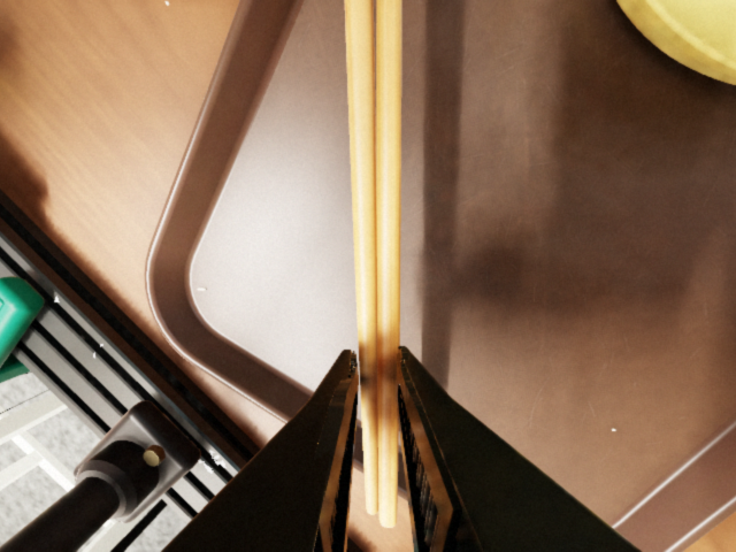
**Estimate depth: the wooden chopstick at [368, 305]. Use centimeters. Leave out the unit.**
9.0

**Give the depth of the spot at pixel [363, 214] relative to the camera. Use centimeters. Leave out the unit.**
8.4

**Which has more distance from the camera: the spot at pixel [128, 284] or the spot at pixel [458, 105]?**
spot at pixel [128, 284]

